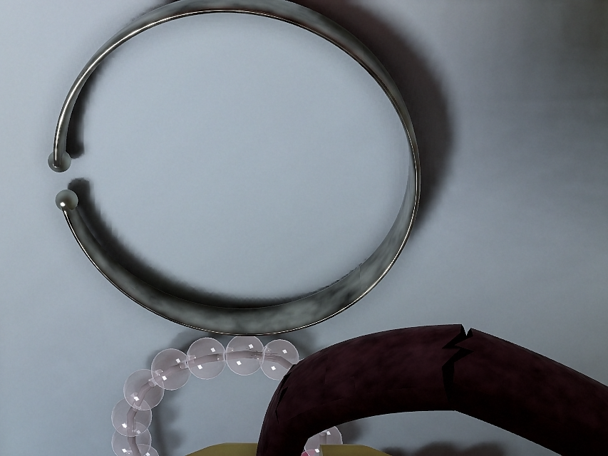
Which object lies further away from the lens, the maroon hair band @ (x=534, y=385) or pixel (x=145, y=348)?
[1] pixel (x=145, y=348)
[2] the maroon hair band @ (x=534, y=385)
[1]
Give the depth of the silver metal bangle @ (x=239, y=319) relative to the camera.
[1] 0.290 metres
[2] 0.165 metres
[2]
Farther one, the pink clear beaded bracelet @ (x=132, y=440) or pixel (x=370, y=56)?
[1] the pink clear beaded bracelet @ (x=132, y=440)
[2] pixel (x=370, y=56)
[1]
